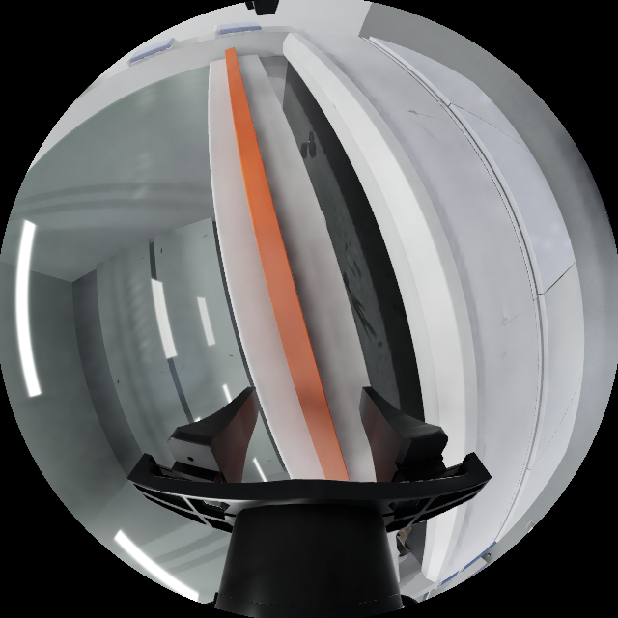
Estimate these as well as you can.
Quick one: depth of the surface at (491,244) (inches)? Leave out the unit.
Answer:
7.3
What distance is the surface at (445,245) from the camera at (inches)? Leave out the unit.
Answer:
6.3
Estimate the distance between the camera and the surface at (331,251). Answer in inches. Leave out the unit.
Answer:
7.5
